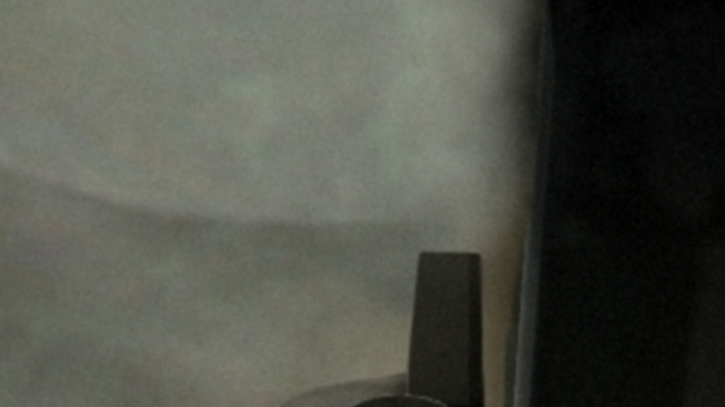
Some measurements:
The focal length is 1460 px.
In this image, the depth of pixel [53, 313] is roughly 164 millimetres.
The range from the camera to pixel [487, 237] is 177 millimetres.
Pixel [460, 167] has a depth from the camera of 168 millimetres.
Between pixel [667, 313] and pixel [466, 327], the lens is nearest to pixel [466, 327].
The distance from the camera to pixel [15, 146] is 156 millimetres.
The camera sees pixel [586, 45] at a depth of 158 millimetres.
